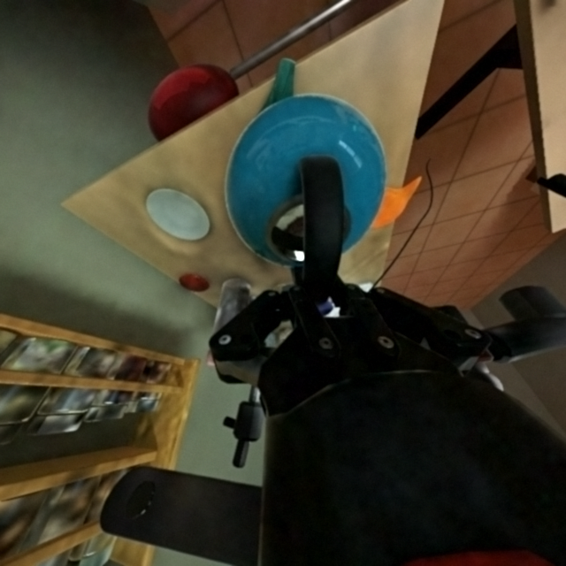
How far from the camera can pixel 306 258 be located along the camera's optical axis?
0.401 ft

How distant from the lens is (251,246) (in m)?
0.225

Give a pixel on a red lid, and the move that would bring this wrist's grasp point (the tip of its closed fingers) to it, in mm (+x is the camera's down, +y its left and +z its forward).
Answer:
(196, 285), offset (10, 262, 279)

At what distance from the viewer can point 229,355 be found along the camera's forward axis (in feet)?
0.248

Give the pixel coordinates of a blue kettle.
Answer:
[268, 171]

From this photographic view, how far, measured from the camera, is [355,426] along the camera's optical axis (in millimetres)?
31

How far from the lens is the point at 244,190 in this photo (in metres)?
0.168

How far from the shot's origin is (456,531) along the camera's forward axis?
0.066 ft

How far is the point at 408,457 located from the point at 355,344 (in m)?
0.053

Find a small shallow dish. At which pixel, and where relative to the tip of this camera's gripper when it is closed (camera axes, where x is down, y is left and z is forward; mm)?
(187,215), offset (-114, 197, 123)

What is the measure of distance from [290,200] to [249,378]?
0.150 meters

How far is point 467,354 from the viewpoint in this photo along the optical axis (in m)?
0.076

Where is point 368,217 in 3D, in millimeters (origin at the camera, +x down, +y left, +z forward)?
(-74, -98, 190)

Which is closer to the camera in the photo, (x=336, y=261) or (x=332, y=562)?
(x=332, y=562)

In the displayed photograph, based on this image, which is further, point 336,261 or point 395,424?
point 336,261

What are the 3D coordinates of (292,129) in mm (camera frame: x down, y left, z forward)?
(-128, -8, 139)

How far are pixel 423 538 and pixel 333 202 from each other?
0.124m

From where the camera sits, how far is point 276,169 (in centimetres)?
14.8

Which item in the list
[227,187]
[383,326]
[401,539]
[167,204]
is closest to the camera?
[401,539]

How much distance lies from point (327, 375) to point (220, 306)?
37.7cm
